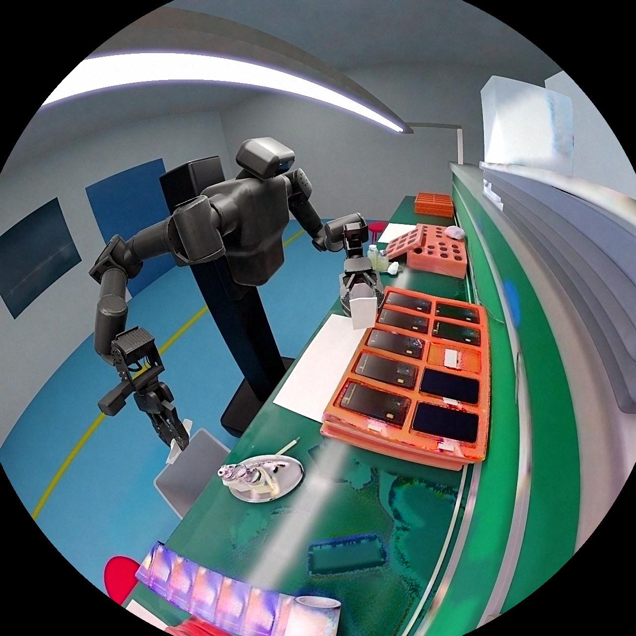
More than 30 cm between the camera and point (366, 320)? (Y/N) Y.
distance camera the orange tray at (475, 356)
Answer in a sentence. It's roughly 59.2 cm from the lens.
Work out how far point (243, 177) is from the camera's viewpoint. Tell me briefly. Depth: 54.0 cm.
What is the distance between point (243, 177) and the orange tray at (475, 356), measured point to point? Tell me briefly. Approximately 81.6 cm.
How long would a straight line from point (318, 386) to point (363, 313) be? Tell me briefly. Around 29.0 cm.
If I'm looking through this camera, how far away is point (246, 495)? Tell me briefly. 47.1 cm, roughly.
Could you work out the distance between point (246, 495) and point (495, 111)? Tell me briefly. Close to 109.0 cm.
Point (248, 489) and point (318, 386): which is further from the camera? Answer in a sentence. Point (318, 386) is farther.
